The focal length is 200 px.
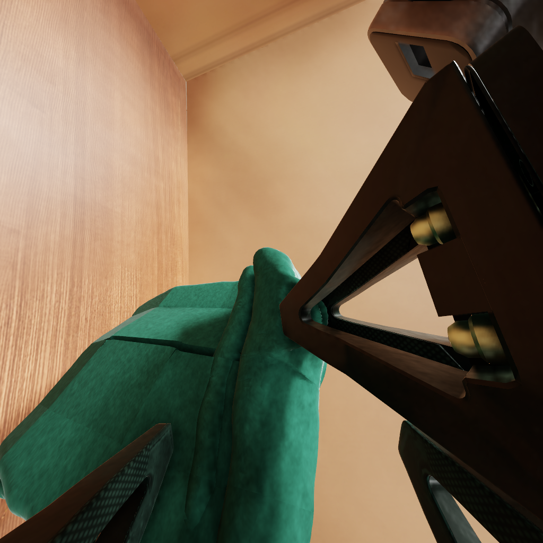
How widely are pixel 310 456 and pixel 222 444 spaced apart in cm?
3.8

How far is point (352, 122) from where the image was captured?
445 millimetres

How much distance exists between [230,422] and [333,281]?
8.1 cm

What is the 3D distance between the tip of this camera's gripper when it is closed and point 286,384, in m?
0.019

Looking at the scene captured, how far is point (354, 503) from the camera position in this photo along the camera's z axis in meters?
0.314

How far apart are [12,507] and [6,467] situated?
0.025 m

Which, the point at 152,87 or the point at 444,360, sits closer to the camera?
the point at 444,360

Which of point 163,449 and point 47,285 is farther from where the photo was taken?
point 47,285

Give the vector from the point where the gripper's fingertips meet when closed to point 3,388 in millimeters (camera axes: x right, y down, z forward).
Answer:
(-262, 46, 111)

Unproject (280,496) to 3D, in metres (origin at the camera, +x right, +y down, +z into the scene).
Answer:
(0.003, 0.079, 0.070)

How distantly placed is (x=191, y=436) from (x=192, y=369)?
0.030m

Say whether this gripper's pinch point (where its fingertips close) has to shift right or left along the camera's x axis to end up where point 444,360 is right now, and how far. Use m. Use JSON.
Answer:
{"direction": "right", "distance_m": 0.047}

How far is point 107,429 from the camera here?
100mm

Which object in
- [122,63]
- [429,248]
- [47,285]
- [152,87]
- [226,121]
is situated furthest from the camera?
[226,121]

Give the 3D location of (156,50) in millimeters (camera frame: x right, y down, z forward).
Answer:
(-293, -563, 504)

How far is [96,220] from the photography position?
11.67 inches

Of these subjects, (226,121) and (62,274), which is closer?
(62,274)

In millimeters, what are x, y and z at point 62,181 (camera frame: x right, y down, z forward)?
(-278, -119, 262)

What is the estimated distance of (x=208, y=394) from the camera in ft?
0.325

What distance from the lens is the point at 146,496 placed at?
0.063m

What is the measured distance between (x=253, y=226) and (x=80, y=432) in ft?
1.340

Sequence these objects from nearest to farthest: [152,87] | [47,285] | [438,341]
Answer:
[438,341], [47,285], [152,87]

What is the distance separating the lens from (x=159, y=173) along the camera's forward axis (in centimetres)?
44.1

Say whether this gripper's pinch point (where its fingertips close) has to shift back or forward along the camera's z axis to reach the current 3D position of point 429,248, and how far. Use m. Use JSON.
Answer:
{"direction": "back", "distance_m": 0.035}

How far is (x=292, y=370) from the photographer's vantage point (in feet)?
0.309

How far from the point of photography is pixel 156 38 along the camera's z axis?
0.513m

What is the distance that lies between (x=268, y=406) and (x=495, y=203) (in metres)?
0.092
